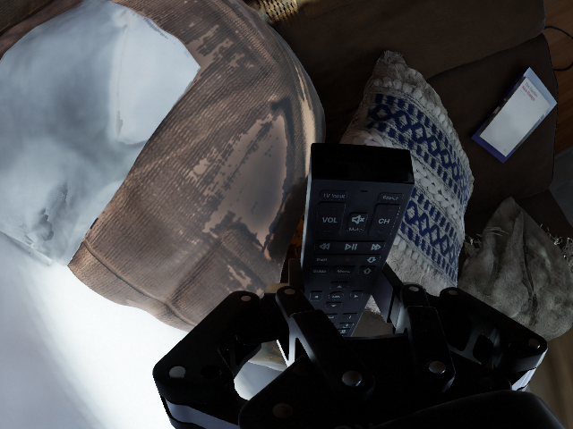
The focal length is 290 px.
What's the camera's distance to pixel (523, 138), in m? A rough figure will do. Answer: 0.53 m
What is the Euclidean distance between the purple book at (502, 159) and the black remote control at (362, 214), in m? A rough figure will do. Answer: 0.72 m
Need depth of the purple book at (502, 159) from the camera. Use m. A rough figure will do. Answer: 0.59 m
